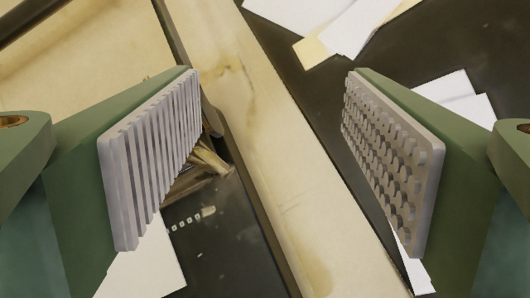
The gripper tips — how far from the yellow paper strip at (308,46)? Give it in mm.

The gap is 250 millimetres.

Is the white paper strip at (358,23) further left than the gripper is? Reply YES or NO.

NO

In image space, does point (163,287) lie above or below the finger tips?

In the picture, point (163,287) is below the finger tips.

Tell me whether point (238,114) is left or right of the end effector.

Left for point (238,114).

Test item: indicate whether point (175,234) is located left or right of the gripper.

Easy: left.

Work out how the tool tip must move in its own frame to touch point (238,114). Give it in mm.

It's 34 millimetres left, 72 millimetres down and 232 millimetres forward.

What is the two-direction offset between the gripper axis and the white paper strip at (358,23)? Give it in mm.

Go 80 millimetres right and 14 millimetres up.

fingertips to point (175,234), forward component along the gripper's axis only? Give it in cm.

About 16.0 centimetres along the axis.

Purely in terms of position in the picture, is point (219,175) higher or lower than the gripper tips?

Point (219,175) is lower in the picture.

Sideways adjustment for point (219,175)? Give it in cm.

4.8 centimetres left.

